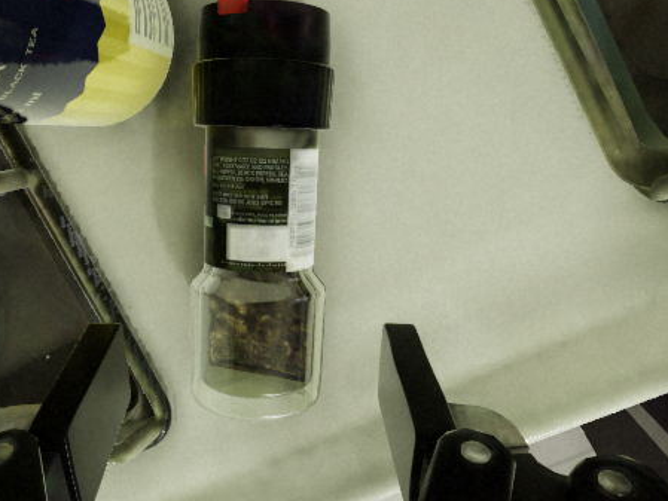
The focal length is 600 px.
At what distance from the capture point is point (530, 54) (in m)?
0.189

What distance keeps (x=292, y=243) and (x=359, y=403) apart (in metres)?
0.073

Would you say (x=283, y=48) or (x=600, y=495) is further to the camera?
(x=283, y=48)

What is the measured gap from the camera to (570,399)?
19.5cm

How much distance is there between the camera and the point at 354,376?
212mm

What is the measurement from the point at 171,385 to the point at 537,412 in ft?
0.419

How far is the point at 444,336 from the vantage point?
0.677 feet

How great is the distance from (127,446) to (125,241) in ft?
0.234

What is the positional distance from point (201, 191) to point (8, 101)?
86 mm

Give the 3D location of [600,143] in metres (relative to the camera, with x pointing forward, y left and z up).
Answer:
(0.189, -0.080, 0.032)

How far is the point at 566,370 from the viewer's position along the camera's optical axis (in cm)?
19.9

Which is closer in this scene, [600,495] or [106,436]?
[600,495]

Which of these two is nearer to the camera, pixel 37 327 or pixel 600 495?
pixel 600 495

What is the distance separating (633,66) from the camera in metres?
0.203

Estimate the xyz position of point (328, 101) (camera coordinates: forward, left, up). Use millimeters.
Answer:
(169, 2, 42)

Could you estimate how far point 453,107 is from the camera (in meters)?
0.193

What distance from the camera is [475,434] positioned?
9.7cm

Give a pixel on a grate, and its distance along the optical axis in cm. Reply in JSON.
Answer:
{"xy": [26, 173], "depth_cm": 19.9}

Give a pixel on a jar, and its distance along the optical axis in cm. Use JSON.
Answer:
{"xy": [258, 238], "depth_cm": 16.7}
